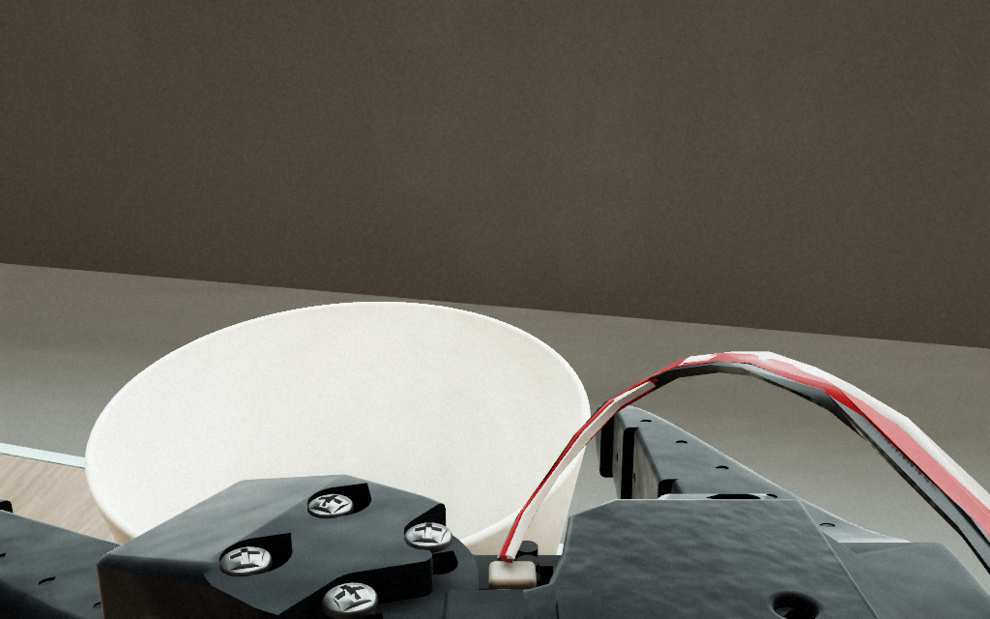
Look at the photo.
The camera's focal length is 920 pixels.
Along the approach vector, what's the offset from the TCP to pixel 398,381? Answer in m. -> 0.016 m
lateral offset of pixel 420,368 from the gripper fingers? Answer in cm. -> 1.5 cm left
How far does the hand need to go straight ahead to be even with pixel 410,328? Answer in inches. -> 0.6 in
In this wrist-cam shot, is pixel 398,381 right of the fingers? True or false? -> false
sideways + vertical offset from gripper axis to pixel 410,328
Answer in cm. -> 1.6 cm left, 1.1 cm up
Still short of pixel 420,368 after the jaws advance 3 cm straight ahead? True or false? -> false
